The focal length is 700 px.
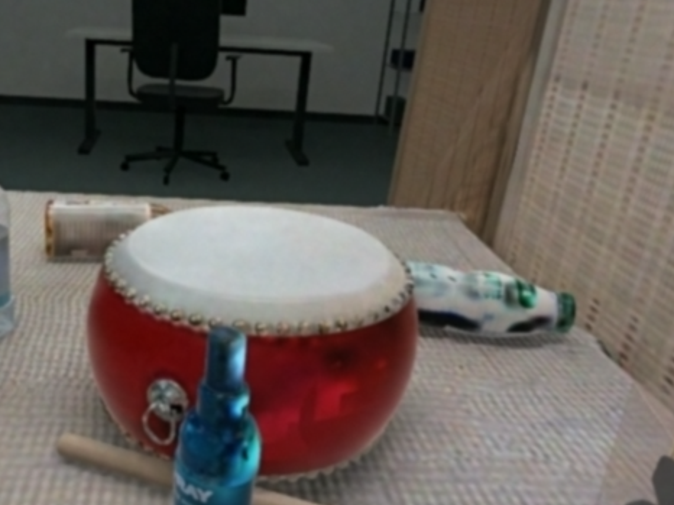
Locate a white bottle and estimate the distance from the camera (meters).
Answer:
(505, 301), 0.684 meters

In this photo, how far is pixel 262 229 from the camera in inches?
20.93

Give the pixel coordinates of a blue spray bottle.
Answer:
(217, 468)

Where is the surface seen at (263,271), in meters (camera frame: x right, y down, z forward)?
(-0.050, 0.012, 0.453)

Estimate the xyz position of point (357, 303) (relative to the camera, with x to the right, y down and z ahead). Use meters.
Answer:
(0.010, 0.031, 0.435)

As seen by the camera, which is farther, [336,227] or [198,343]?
[336,227]

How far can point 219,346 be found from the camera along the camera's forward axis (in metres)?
0.306

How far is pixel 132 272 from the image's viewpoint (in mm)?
439

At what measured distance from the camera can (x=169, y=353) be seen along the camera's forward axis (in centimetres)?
40.5

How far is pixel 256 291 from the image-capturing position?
421 mm

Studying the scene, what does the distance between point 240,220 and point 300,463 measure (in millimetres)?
198

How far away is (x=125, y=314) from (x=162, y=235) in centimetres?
9.2

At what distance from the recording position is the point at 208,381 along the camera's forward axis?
31.5cm

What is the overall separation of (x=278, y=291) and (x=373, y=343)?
2.60 inches

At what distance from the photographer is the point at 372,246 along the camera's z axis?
1.709ft

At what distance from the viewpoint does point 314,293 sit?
429mm

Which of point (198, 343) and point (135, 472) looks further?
point (135, 472)

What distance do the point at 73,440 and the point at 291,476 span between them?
14.4 centimetres
